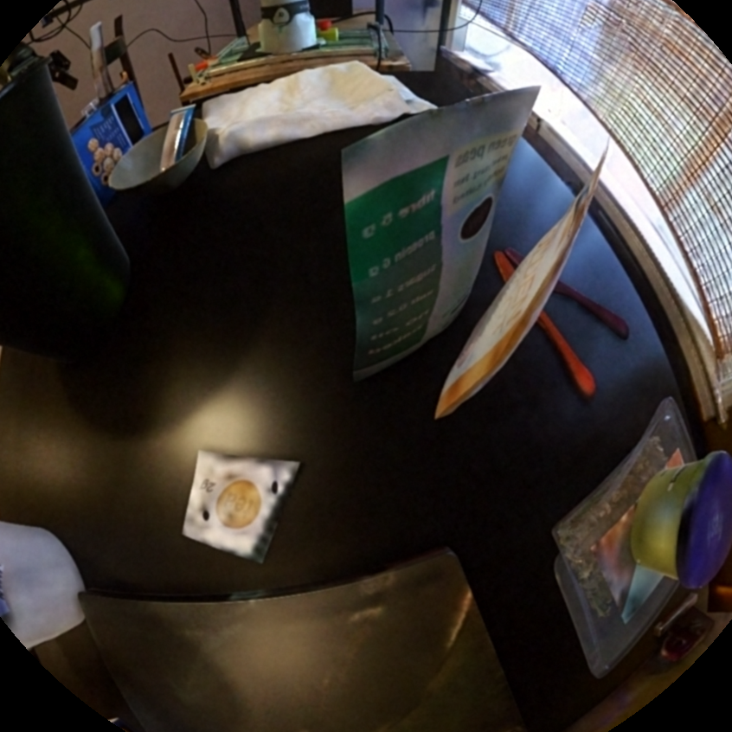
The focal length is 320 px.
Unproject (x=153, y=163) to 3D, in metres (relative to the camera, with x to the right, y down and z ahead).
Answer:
(-0.339, -0.311, 0.345)

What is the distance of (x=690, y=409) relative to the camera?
537 mm

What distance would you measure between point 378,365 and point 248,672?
289 mm

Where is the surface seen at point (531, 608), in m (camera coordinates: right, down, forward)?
(0.145, 0.219, 0.196)

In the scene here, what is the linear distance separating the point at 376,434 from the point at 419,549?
0.101 meters

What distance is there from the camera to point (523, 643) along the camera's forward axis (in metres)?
0.184

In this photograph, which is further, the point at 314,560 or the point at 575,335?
the point at 575,335

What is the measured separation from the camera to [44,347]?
0.204m

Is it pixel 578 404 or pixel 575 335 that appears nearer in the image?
pixel 578 404

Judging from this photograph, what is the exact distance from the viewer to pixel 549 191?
0.341m

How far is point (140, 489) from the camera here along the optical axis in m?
0.229

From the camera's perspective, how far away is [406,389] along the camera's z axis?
0.260 m

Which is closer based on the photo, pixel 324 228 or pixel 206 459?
pixel 206 459

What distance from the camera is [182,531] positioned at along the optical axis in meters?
0.220

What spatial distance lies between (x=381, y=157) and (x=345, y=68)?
1.975 feet

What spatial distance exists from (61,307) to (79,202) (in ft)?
0.324

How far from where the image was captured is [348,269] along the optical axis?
29.6 cm
